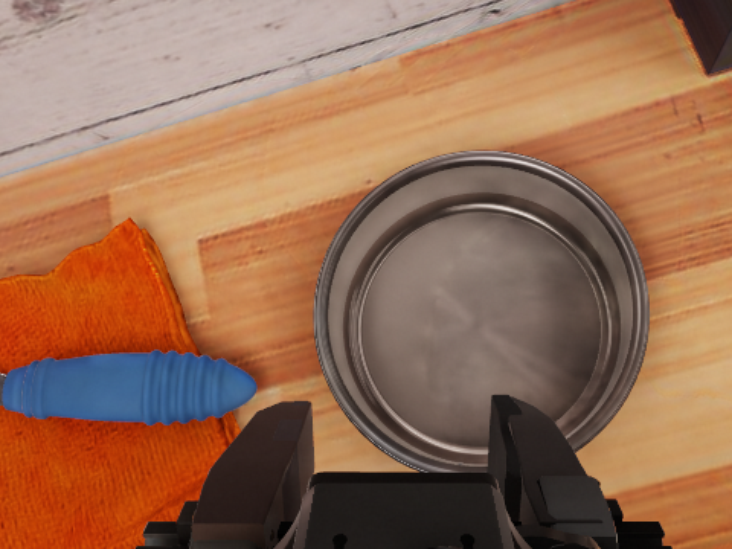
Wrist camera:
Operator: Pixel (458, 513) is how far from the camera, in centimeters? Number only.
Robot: 9.0
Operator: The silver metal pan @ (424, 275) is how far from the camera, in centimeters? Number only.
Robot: 23.4
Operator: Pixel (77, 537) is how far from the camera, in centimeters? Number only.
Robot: 22.5
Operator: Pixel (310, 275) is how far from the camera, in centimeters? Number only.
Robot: 24.3
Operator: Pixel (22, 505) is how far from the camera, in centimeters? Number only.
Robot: 23.2
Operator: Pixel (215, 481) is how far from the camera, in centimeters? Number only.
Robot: 13.3
